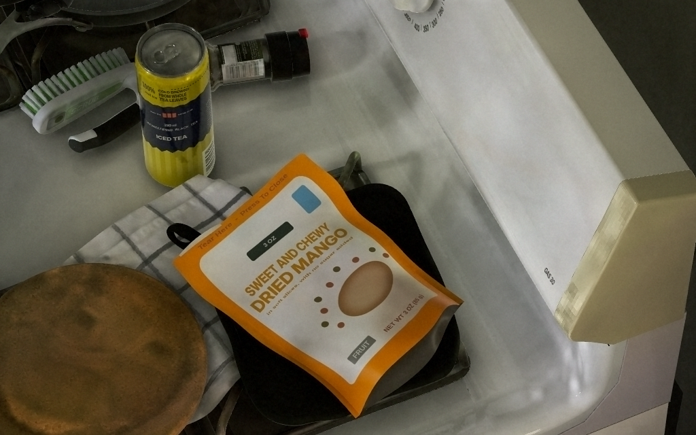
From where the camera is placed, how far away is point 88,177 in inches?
86.69

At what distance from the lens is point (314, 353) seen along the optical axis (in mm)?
2022

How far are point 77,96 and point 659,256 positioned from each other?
1.768 ft

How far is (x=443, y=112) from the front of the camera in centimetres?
205.5

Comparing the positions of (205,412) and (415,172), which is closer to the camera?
(205,412)

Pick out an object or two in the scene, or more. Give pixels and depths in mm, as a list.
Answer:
- grate (353,166): 2166 mm
- can (174,134): 2131 mm
- pepper grinder (236,66): 2227 mm

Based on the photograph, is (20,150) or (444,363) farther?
(20,150)

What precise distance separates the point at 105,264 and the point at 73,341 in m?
0.075

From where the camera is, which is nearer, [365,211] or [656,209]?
[656,209]

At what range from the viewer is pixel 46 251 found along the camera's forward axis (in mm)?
2159

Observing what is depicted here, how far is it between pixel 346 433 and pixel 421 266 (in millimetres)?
141

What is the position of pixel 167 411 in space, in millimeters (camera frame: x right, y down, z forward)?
(-134, 144, 2015)

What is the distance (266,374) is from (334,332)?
6.2 centimetres

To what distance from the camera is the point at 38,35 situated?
91.25 inches

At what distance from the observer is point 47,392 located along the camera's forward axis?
6.636 ft

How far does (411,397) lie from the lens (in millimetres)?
2082

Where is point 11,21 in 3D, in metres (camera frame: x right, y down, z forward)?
(-0.268, -0.157, 2.170)

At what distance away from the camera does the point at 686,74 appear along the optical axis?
2262 millimetres
